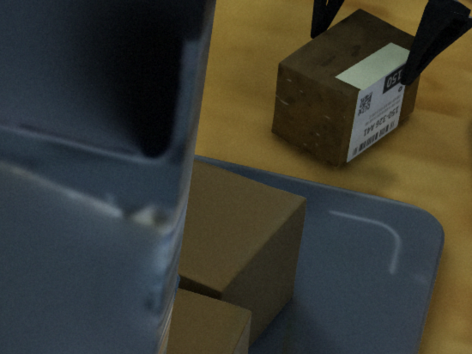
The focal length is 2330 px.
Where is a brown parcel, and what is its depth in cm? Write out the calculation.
Pixel: (347, 71)
Opposite edges: (311, 40), (381, 137)
Apparent size = sqrt((381 - 311)**2 + (137 - 40)**2) = 120 px
Real size ~ 10.3 cm
Depth = focal length * real size / apparent size = 2330 * 10.3 / 120 = 200.0 cm
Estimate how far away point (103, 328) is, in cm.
140.9
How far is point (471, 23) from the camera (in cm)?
193.5
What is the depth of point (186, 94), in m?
1.30
